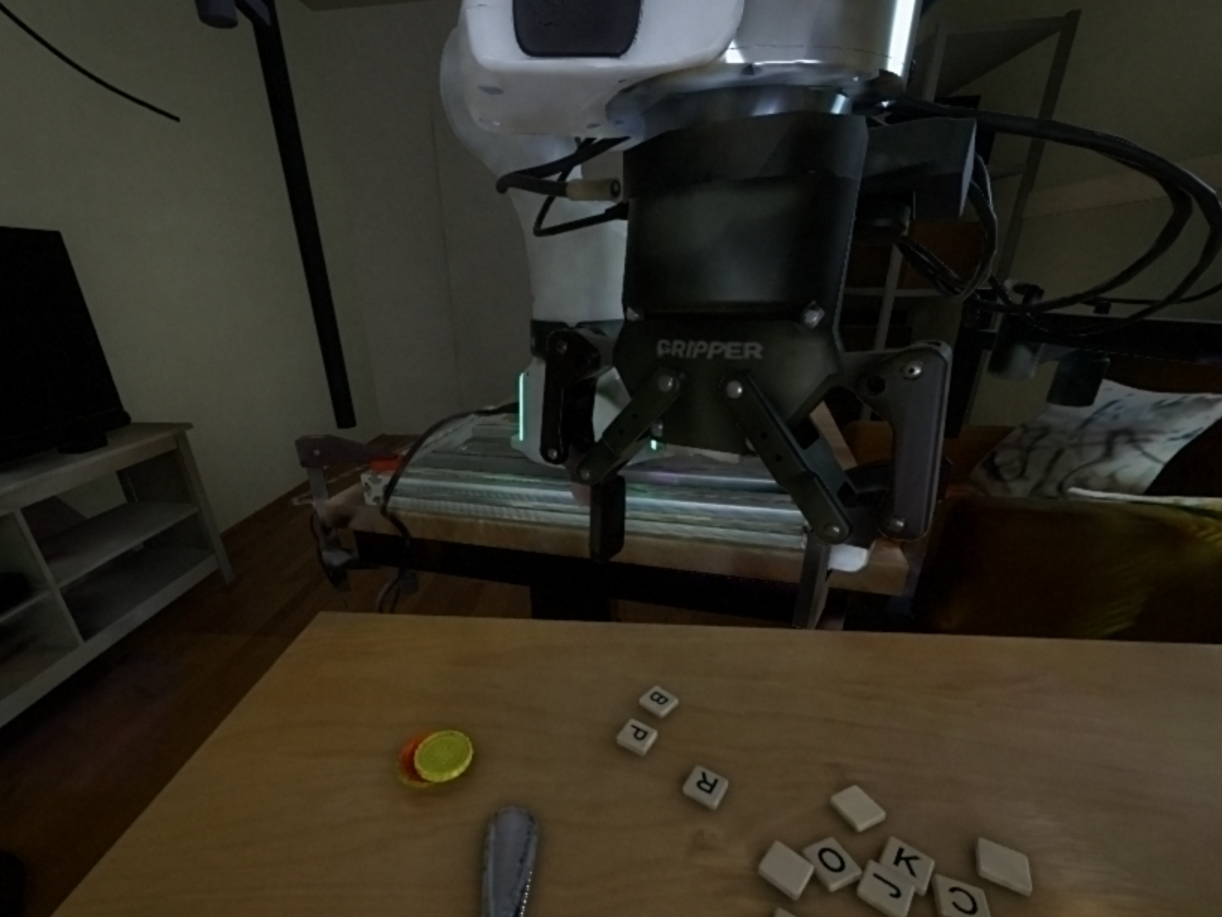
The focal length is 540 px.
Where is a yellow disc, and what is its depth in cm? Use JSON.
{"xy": [438, 764], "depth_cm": 29.8}
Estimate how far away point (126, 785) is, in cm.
121.1
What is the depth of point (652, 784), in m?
0.30
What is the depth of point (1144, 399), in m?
1.24
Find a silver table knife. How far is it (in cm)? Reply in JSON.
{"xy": [512, 869], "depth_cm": 25.0}
